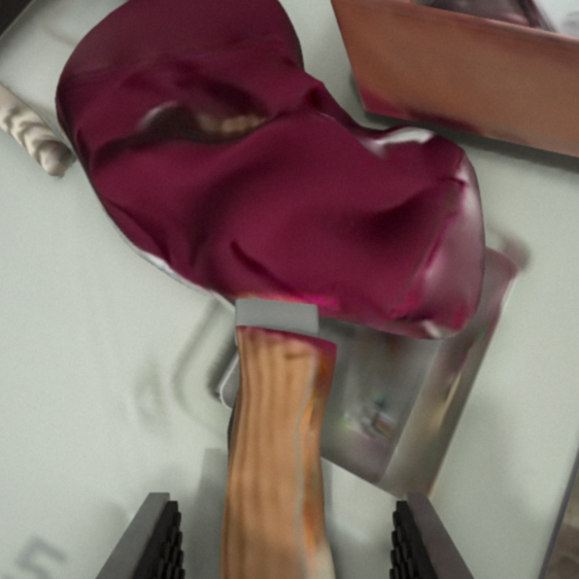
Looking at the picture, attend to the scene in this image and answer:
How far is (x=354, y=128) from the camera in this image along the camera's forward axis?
125 mm

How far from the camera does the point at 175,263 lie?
0.124 meters

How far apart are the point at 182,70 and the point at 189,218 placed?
49 mm

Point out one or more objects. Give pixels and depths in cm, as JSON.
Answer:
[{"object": "maroon cloth", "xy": [233, 207], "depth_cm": 10.7}]

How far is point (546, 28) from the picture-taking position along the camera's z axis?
0.107 metres

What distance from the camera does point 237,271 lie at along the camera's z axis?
10.7 centimetres

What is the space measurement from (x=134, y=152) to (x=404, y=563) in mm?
117

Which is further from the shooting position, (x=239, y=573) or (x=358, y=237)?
(x=358, y=237)

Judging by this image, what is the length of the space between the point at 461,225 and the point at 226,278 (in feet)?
0.225

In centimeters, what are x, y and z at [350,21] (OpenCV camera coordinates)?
(1.6, -7.0, 10.5)

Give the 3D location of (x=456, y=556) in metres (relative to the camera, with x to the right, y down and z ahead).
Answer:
(0.029, 0.047, 0.067)

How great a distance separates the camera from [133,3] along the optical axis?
0.436 feet

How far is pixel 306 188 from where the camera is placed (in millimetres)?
107

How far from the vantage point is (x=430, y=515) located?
77 millimetres

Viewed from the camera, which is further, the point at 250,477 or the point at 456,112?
the point at 456,112

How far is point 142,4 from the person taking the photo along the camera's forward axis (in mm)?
133

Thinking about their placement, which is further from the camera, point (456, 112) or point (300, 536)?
point (456, 112)

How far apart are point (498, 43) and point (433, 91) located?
22mm
